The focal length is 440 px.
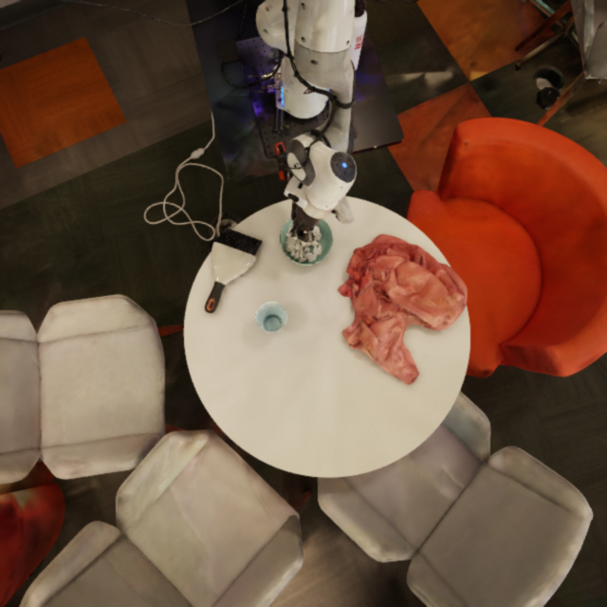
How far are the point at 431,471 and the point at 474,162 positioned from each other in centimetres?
115.7

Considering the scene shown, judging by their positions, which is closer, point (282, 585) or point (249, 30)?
point (282, 585)

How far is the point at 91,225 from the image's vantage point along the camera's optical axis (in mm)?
2246

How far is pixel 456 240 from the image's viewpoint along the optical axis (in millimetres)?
1807

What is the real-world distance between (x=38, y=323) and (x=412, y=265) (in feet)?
5.957

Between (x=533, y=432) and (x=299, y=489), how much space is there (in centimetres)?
113.0

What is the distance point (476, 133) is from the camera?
1535mm

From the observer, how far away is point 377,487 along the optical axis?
1560mm

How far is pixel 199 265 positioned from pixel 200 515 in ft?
3.831

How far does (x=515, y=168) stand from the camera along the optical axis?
163.3cm

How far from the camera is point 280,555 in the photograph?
1.422m

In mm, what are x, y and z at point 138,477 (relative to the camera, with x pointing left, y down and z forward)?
(532, 563, 1416)

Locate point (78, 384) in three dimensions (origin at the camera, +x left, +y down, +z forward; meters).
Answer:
(0.836, 0.301, 1.626)

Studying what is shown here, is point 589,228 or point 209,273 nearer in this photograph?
point 209,273

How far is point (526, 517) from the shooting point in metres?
1.316

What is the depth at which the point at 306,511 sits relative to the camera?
1969mm

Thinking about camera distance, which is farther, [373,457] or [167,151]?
[167,151]
